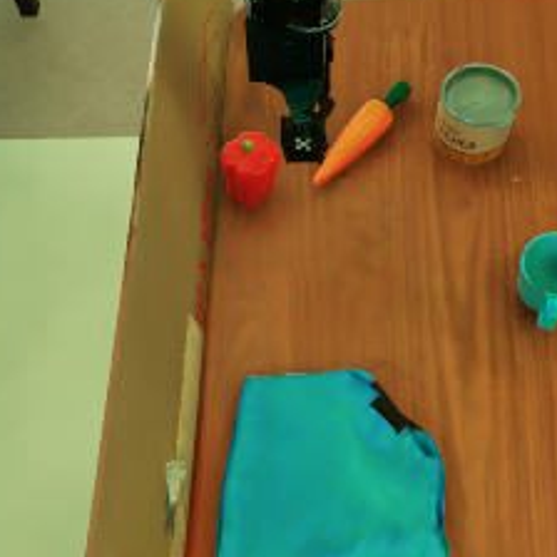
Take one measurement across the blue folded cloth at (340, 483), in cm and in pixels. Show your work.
True size ≈ 16.0 cm
Edges: (221, 493), (444, 476)
Size in the image = sqrt((444 - 221)^2 + (493 - 476)^2) = 224 px
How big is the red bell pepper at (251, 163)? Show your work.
True size ≈ 6.1 cm
Edges: (251, 131), (251, 205)
Size in the image = 205 - 131 = 74 px
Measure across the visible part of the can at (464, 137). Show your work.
True size ≈ 5.9 cm
Edges: (434, 129), (502, 148)
Size in the image = sqrt((502 - 434)^2 + (148 - 129)^2) = 71 px
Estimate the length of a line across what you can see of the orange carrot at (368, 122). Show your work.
True size ≈ 11.9 cm
Edges: (313, 178), (407, 84)
Size in the image = sqrt((407 - 313)^2 + (178 - 84)^2) = 133 px
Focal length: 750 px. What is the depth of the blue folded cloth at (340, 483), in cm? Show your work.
Depth = focal length * true size / size in the image = 750 * 16.0 / 224 = 53.6 cm
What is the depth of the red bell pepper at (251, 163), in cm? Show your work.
Depth = focal length * true size / size in the image = 750 * 6.1 / 74 = 61.8 cm
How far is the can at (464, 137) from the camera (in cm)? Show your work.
Depth = focal length * true size / size in the image = 750 * 5.9 / 71 = 62.3 cm
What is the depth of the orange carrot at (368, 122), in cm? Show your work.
Depth = focal length * true size / size in the image = 750 * 11.9 / 133 = 67.1 cm
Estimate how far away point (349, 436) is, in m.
0.545
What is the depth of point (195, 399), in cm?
59.4
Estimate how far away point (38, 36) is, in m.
1.739
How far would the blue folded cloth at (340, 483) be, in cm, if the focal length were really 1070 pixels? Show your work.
Depth = focal length * true size / size in the image = 1070 * 16.0 / 224 = 76.4 cm
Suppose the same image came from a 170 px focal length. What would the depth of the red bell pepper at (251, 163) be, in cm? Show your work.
Depth = focal length * true size / size in the image = 170 * 6.1 / 74 = 14.0 cm
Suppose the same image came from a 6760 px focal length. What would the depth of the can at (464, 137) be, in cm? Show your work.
Depth = focal length * true size / size in the image = 6760 * 5.9 / 71 = 561.7 cm
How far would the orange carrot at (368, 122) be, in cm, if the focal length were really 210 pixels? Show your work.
Depth = focal length * true size / size in the image = 210 * 11.9 / 133 = 18.8 cm
